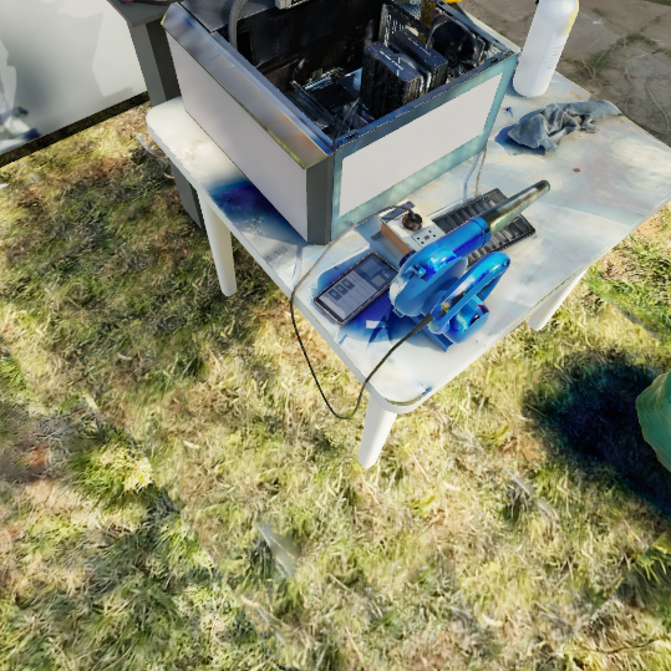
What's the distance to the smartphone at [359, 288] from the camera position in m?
approximately 0.983 metres
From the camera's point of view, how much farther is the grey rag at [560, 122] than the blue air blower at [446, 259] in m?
approximately 0.328 metres
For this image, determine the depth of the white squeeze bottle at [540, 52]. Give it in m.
approximately 1.138 metres
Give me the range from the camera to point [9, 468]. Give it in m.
approximately 1.574 metres
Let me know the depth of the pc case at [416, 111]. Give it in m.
approximately 0.899 metres
